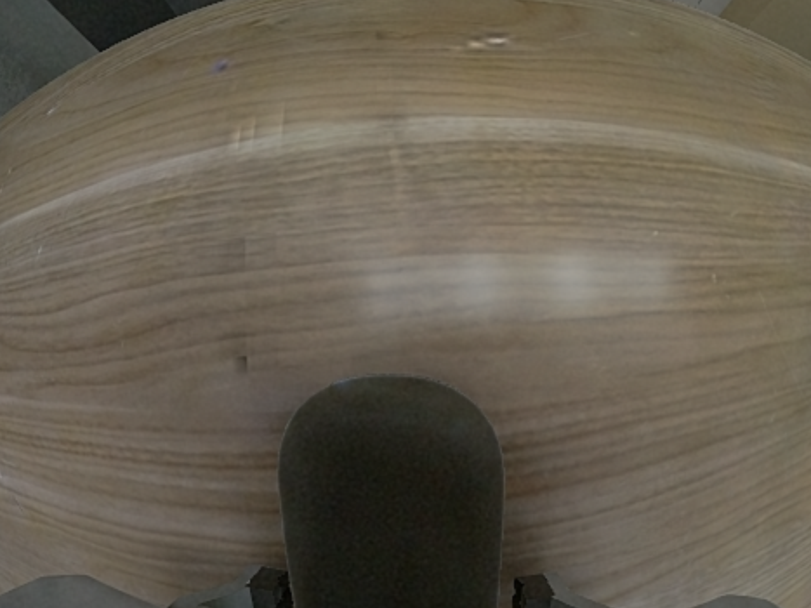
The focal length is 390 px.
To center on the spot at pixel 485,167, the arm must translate right.
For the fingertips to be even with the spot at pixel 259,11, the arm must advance one centimetre.
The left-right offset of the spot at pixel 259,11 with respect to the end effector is eight centimetres to the left.
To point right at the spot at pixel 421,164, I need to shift one centimetre to the right and fifteen centimetres up.
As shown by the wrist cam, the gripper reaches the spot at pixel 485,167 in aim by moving up.
